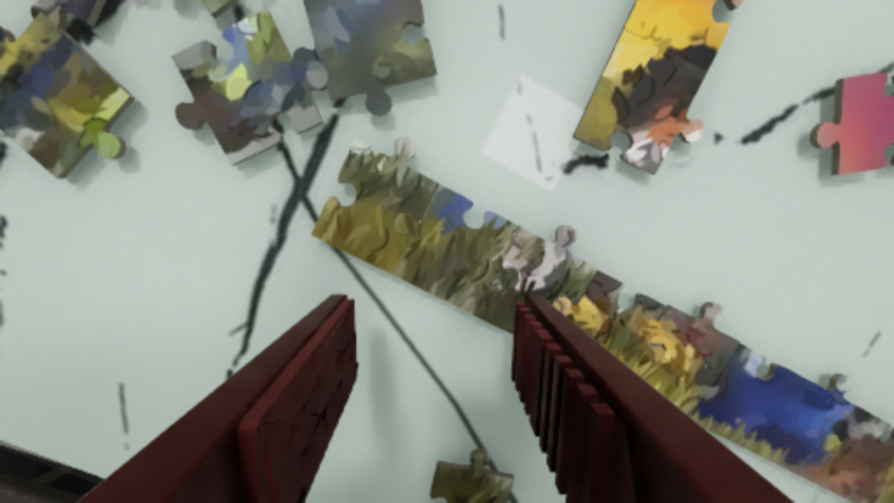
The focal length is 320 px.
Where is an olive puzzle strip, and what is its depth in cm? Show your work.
Pixel: (402, 194)
Edge pixels: (338, 176), (504, 257)
Apparent size = √((504 − 338)² + (257 − 176)²) = 185 px
Actual size ≈ 5.5 cm
Depth = focal length × actual size / apparent size = 320 × 5.5 / 185 = 9.5 cm
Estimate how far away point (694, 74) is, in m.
0.092
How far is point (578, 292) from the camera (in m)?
0.101
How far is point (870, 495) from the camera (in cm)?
11.6
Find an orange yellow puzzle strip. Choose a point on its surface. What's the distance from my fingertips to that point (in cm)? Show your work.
Where the fingertips would meet: at (436, 339), depth ≈ 7.9 cm
Orange yellow puzzle strip: at (618, 98), depth ≈ 9.2 cm
Ahead = object depth − fingertip depth = 9.2 − 7.9 = 1.3 cm
Right of the fingertips ≈ 5.2 cm
Down from the fingertips ≈ -6.6 cm
Straight-line distance = √(ahead² + right² + down²) = √(1.3² + 5.2² + (-6.6)²) = 8.5 cm
